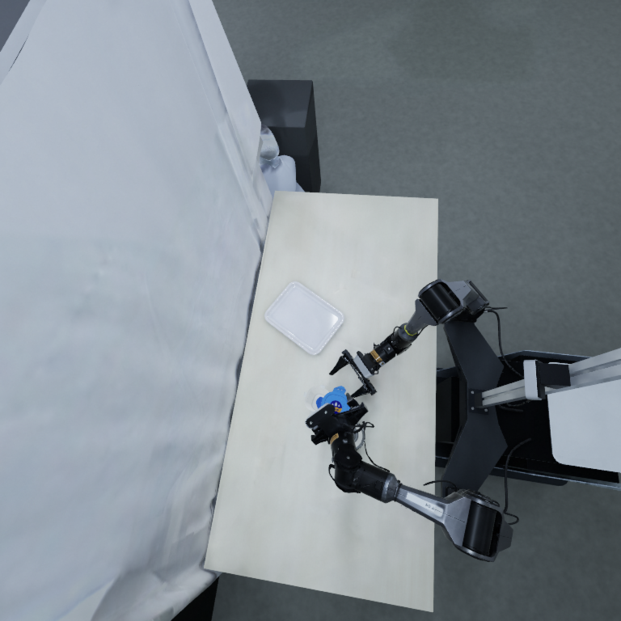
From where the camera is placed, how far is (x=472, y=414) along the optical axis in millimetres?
1076

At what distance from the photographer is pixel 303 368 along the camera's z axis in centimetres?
121.1

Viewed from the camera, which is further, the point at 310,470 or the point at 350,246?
the point at 350,246

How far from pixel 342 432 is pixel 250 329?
603 millimetres

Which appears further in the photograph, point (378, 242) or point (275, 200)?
point (275, 200)

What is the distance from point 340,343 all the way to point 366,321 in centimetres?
12.5

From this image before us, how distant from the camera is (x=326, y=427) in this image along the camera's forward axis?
2.640 ft

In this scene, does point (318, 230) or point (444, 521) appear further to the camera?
point (318, 230)

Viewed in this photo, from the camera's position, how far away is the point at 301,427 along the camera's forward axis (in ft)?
3.764

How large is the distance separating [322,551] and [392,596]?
22.7cm

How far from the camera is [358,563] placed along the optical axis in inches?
39.79

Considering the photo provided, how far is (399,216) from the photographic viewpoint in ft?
4.509

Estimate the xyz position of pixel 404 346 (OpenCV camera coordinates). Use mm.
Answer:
(277, 106, 1003)

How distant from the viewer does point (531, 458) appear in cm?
103.7

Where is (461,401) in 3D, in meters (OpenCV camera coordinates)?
(0.510, 0.307, 1.151)

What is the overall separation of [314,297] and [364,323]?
20.9cm

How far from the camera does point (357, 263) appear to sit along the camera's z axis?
1324 millimetres
